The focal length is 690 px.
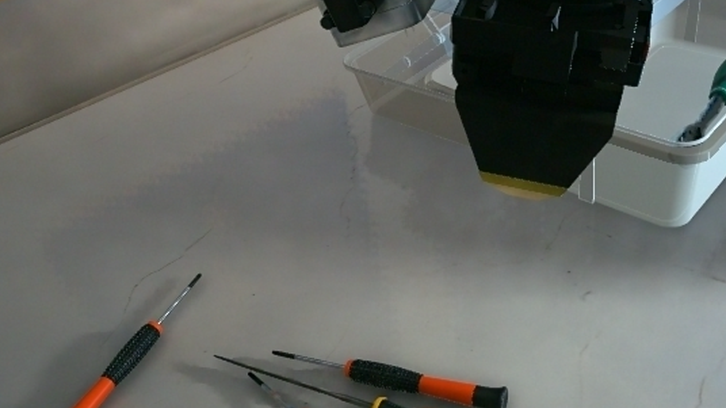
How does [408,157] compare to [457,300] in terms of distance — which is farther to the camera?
[408,157]

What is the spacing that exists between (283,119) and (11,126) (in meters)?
0.292

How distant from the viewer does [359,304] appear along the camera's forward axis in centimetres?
45.7

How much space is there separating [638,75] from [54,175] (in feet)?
1.836

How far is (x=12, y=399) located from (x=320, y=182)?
0.261 metres

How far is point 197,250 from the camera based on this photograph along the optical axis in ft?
1.742

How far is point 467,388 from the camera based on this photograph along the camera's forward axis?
372 mm

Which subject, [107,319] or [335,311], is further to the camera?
[107,319]

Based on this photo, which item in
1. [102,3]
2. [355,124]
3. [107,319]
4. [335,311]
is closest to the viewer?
[335,311]

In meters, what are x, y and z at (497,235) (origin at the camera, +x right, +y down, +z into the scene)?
(0.095, 0.022, 0.484)

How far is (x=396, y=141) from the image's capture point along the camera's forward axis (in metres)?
0.599

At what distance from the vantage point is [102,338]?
47.6cm

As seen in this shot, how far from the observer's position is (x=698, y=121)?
0.515 metres

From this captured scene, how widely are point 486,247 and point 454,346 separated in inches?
3.50

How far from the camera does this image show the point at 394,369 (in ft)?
1.288

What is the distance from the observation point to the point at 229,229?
0.544 m

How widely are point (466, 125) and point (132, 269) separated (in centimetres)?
34.4

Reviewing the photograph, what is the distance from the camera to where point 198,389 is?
42.6cm

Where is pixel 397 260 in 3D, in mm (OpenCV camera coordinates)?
(24, 40, 482)

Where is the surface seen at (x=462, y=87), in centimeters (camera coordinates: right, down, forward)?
(3.8, -4.4, 26.3)

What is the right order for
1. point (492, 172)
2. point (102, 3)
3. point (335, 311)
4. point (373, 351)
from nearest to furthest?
1. point (492, 172)
2. point (373, 351)
3. point (335, 311)
4. point (102, 3)

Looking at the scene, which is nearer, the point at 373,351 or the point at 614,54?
the point at 614,54

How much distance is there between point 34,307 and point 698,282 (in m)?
0.453
